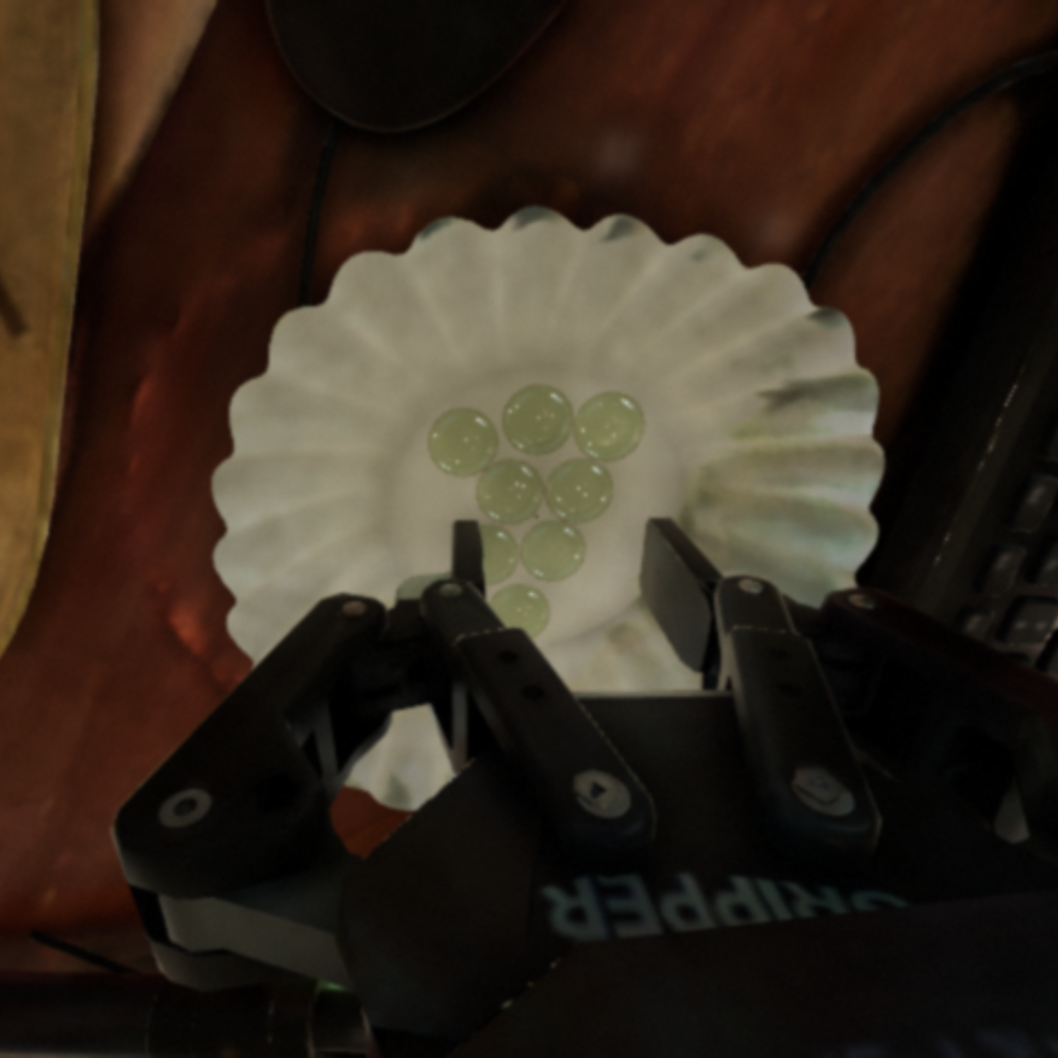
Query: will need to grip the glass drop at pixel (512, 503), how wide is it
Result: My estimate is 0.7 in.
